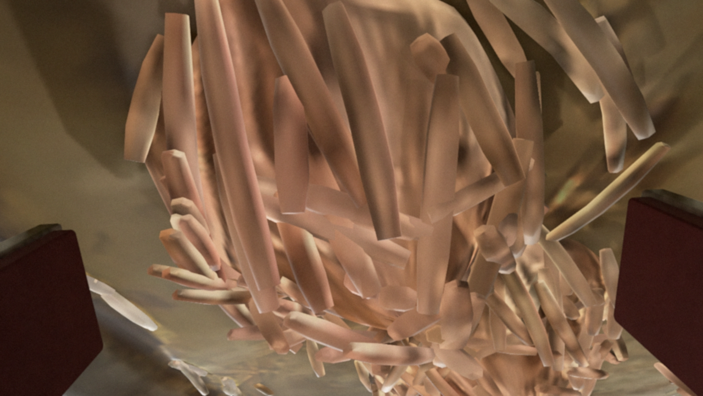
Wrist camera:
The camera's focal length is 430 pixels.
Say whether point (687, 187) is left of the gripper. (Y/N) -> N
Sideways adjustment for point (657, 184)? -> right by 6.4 cm
how far ahead of the gripper tips is point (657, 184) along its axis -> 1.8 cm
To aim at point (534, 311), where should the TCP go, across and up or down? -> right by 4.0 cm and down by 1.6 cm
Point (657, 184) - up or down from the tool axis in the wrist image? -> up
